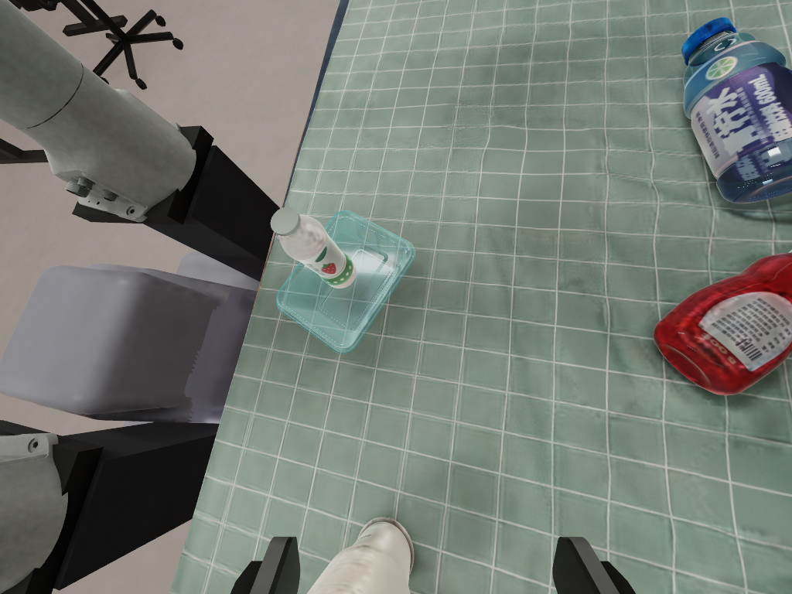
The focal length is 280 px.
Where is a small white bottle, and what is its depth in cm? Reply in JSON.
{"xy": [319, 256], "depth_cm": 23.4}
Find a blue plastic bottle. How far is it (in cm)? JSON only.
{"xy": [749, 131], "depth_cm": 26.7}
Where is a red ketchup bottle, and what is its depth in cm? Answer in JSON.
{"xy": [750, 336], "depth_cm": 23.5}
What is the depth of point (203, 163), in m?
0.48
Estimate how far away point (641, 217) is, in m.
0.32
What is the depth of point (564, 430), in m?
0.28
